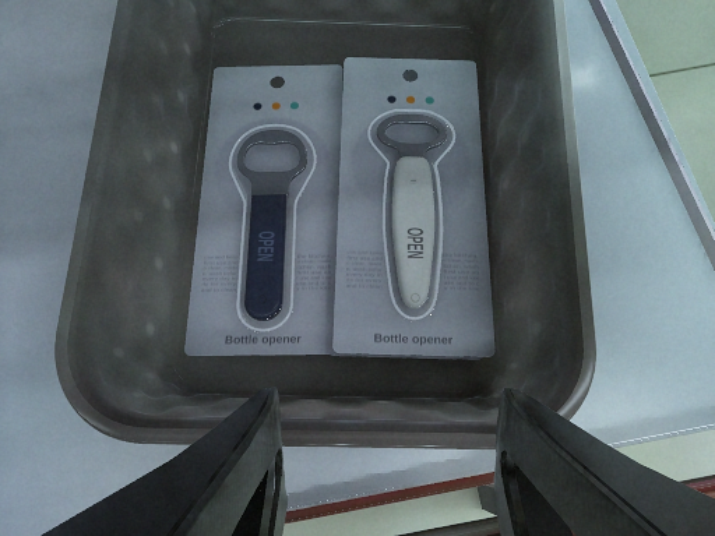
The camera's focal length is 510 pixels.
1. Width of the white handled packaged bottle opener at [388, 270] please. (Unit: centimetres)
7.2
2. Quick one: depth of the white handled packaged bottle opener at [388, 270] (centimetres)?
23.7
